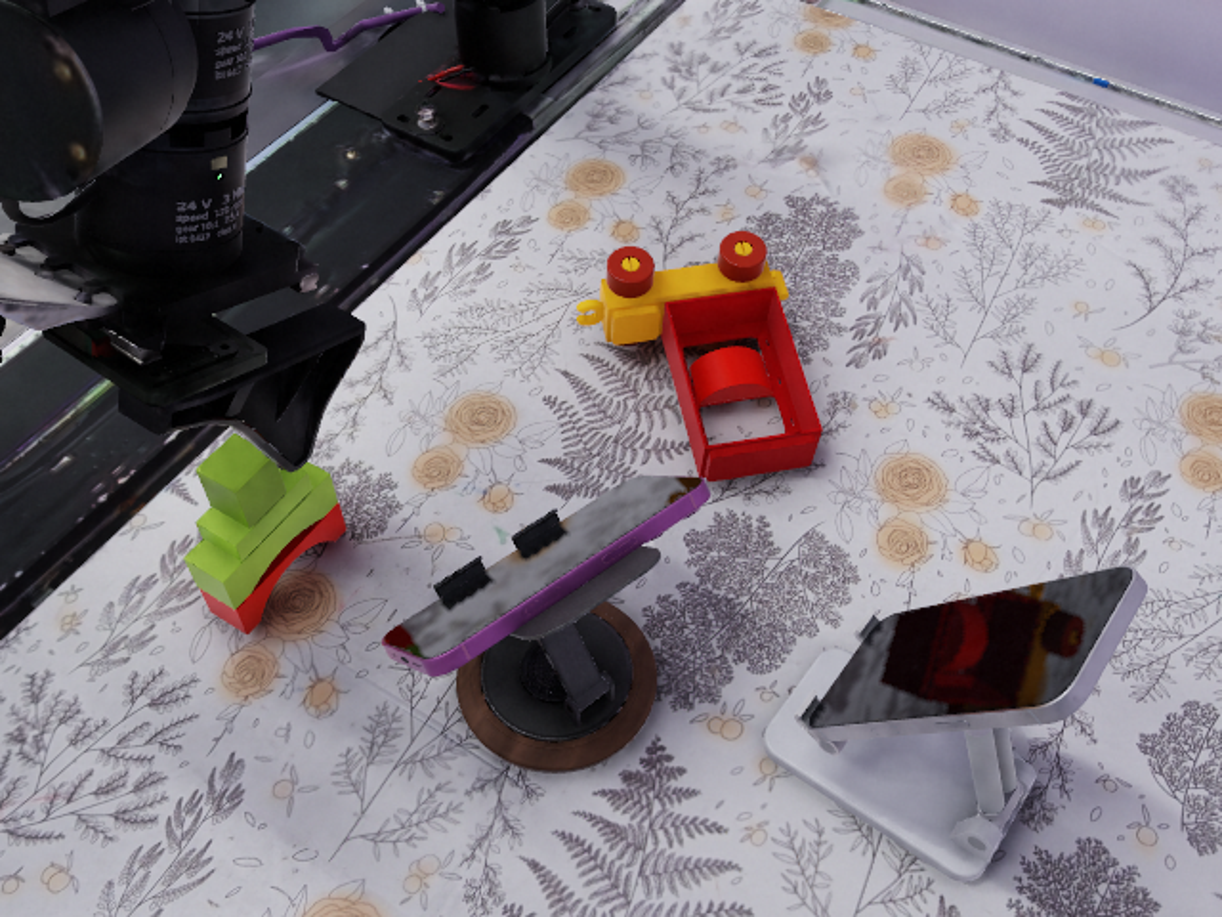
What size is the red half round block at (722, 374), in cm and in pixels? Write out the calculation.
Real size ~ 4.0 cm
Edges: (693, 379), (765, 369)
Size in the image = sqrt((765 - 693)**2 + (379 - 369)**2) = 73 px
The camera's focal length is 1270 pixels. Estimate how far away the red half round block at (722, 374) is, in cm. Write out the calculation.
Distance = focal length * real size / size in the image = 1270 * 4.0 / 73 = 69.6 cm
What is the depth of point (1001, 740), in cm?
52.1
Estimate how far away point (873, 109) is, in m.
0.884
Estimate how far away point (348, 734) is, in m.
0.591
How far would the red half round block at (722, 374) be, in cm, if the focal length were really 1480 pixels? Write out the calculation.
Distance = focal length * real size / size in the image = 1480 * 4.0 / 73 = 81.1 cm
